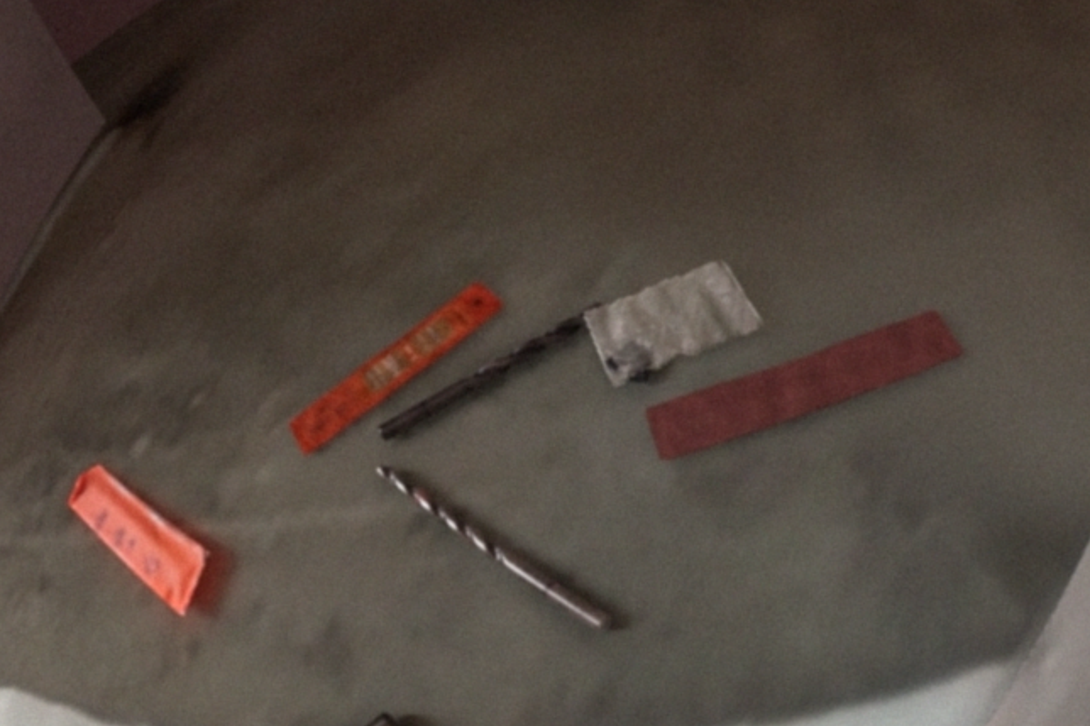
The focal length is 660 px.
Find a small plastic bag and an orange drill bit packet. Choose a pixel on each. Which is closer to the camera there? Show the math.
Small plastic bag: at (672, 329), depth ≈ 24.2 cm
Orange drill bit packet: at (379, 376), depth ≈ 27.0 cm
Depths: 24.2 < 27.0
Closer: small plastic bag
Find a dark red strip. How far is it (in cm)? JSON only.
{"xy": [757, 410], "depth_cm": 21.6}
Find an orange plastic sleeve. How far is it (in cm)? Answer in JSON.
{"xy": [136, 523], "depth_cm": 24.5}
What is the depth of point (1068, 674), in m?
0.128
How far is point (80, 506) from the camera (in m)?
0.263
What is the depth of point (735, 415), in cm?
21.7
